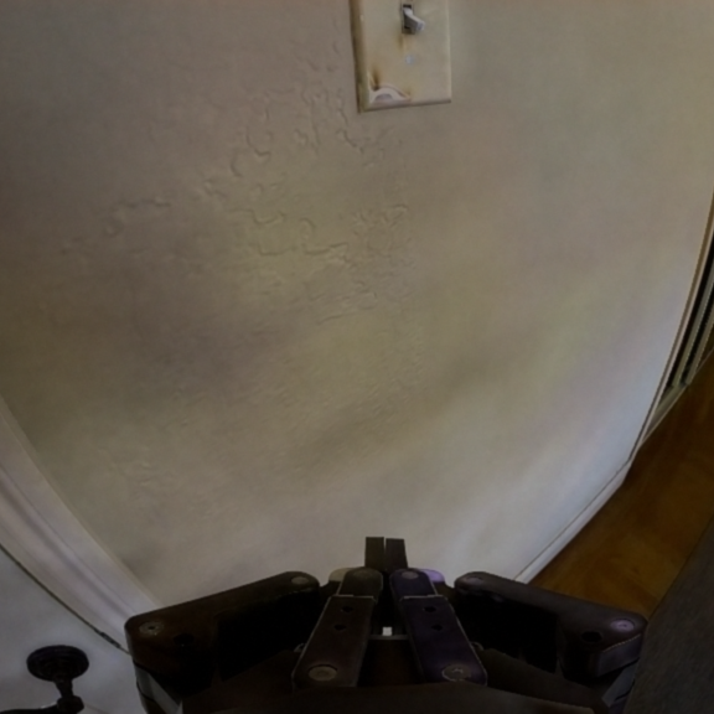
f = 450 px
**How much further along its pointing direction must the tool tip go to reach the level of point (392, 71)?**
7 centimetres

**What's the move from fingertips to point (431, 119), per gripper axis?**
3 centimetres to the right; 25 centimetres up; 11 centimetres forward

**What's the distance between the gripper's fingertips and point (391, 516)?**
35 centimetres

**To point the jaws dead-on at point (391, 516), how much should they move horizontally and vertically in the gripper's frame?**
1 centimetre to the right; 9 centimetres down

